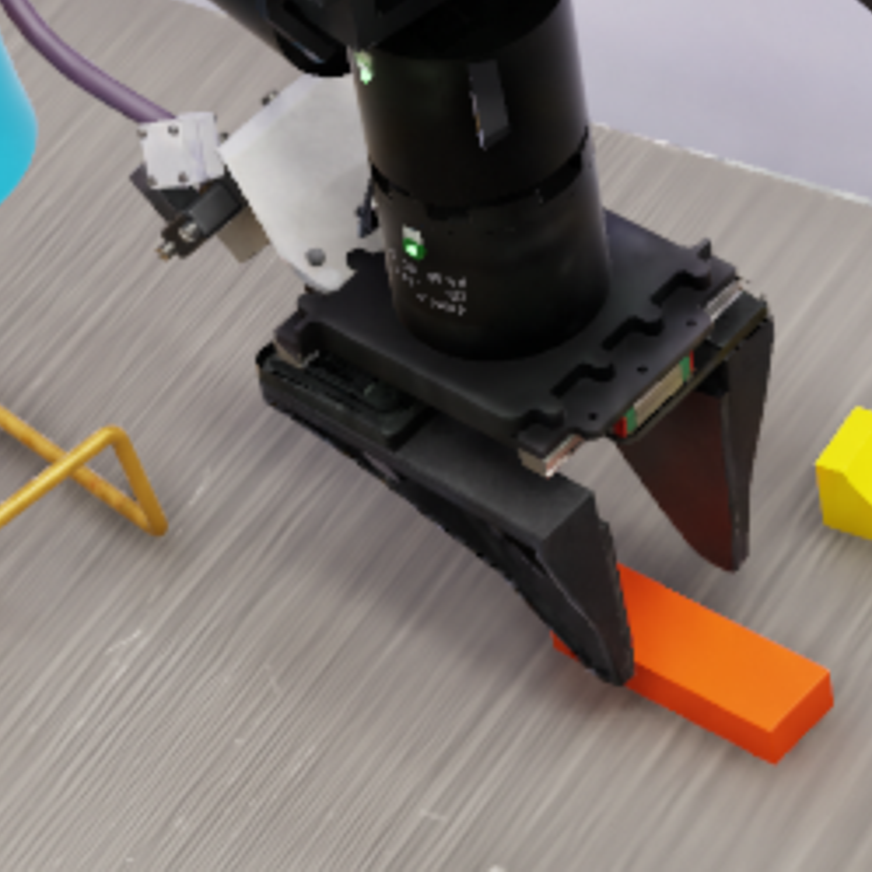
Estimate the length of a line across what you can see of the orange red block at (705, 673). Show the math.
Physical size ≈ 2.9 cm
Edge pixels: (683, 717), (731, 622)
Apparent size = √((731 - 683)² + (717 - 622)²) = 106 px
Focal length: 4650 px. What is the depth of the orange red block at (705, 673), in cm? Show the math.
Depth = focal length × physical size / apparent size = 4650 × 2.9 / 106 = 127.2 cm
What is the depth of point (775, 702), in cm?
122.1
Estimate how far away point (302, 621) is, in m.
1.29
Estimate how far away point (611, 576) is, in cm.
120.6
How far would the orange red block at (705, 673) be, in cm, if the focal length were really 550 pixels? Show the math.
Depth = focal length × physical size / apparent size = 550 × 2.9 / 106 = 15.0 cm
